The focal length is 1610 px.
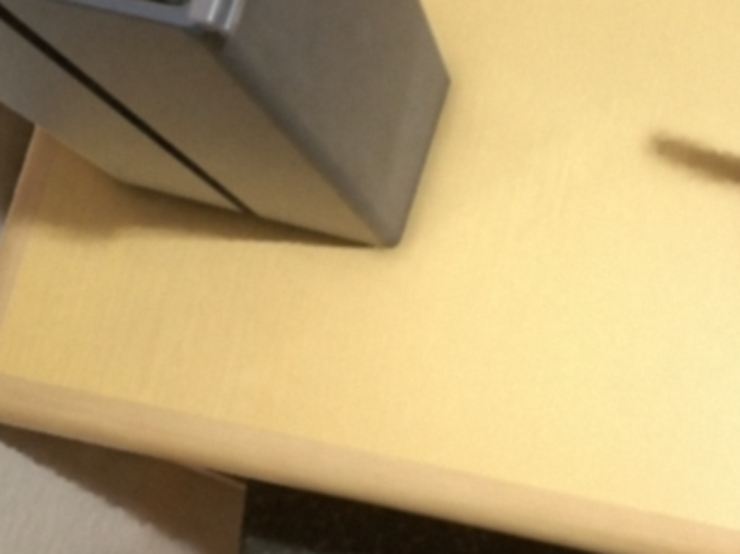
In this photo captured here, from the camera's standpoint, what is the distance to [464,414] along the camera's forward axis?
0.886 meters

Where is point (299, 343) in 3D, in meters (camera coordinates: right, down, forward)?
(-0.040, 0.038, 0.921)

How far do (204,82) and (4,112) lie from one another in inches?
14.18

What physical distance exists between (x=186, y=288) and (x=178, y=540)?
1.562ft

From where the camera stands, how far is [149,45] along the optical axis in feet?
2.099

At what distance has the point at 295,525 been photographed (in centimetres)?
119.7

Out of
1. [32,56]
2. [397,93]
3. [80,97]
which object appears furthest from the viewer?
[397,93]

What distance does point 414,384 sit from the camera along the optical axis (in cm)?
89.7

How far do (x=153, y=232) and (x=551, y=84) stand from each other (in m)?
0.251

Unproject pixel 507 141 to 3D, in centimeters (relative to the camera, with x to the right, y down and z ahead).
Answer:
(7.9, -7.8, 92.1)

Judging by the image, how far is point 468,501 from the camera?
2.867 feet

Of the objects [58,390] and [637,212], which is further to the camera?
[58,390]

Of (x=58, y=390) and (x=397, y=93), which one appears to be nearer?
(x=397, y=93)

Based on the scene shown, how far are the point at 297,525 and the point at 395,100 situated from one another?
1.496 feet

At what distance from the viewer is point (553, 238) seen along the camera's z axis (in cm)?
89.9

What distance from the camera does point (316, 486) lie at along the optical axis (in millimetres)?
906

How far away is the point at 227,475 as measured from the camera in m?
1.343

